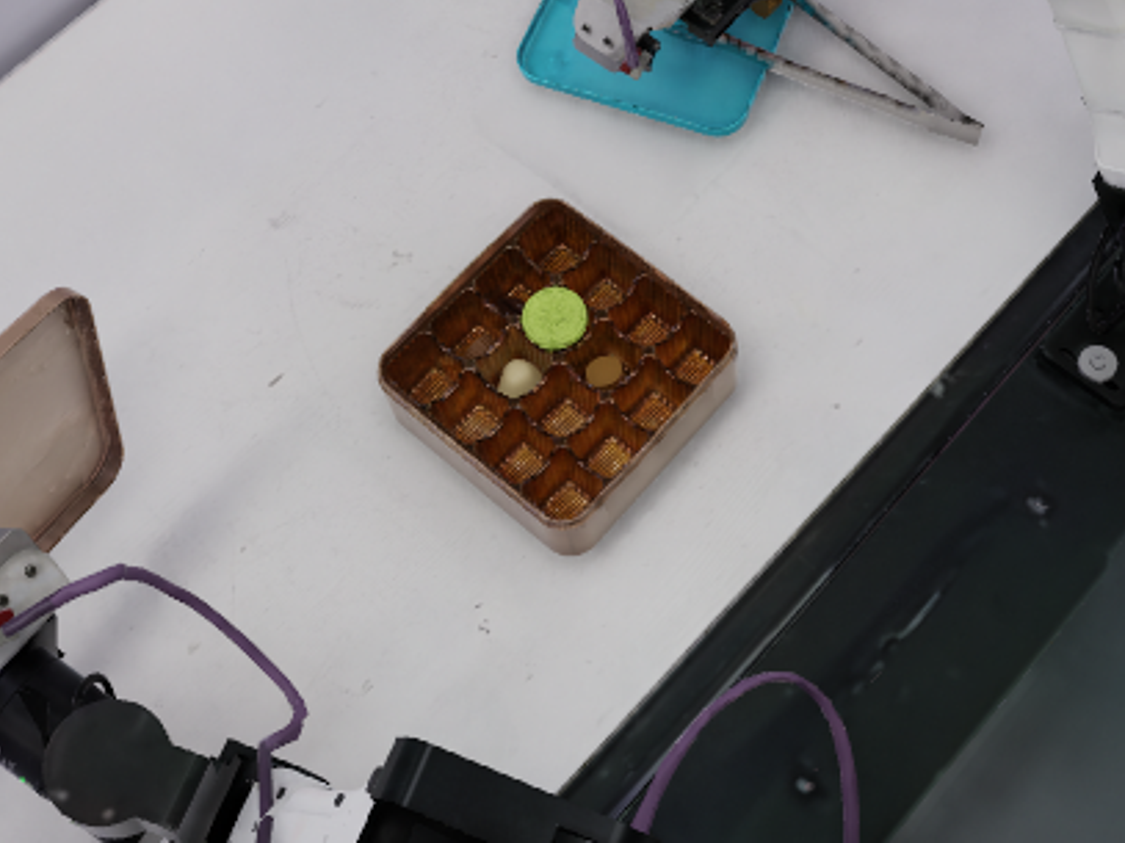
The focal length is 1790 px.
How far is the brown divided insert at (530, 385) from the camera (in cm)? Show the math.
Physical size ≈ 17.7 cm
Edge pixels: (470, 453), (640, 263)
Size in pixels = √((640 − 470)² + (453 − 263)²) = 255 px
Depth = focal length × physical size / size in pixels = 1790 × 17.7 / 255 = 124.2 cm
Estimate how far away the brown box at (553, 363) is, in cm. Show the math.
Physical size ≈ 19.8 cm
Edge pixels: (456, 276), (667, 466)
Size in pixels = √((667 − 456)² + (466 − 276)²) = 284 px
Depth = focal length × physical size / size in pixels = 1790 × 19.8 / 284 = 124.8 cm
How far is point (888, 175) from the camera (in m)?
1.313
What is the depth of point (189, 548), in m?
1.211
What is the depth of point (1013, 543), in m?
1.172
